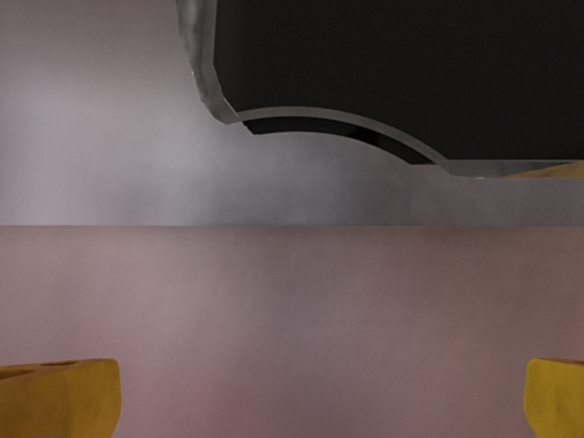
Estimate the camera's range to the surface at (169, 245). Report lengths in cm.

16.8 cm.

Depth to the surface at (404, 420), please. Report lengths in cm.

18.1 cm.

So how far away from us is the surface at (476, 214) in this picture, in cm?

12.9 cm.

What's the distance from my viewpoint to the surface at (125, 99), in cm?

12.3 cm.

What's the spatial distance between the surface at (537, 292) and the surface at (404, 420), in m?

0.080 m.

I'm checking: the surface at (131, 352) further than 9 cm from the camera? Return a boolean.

True

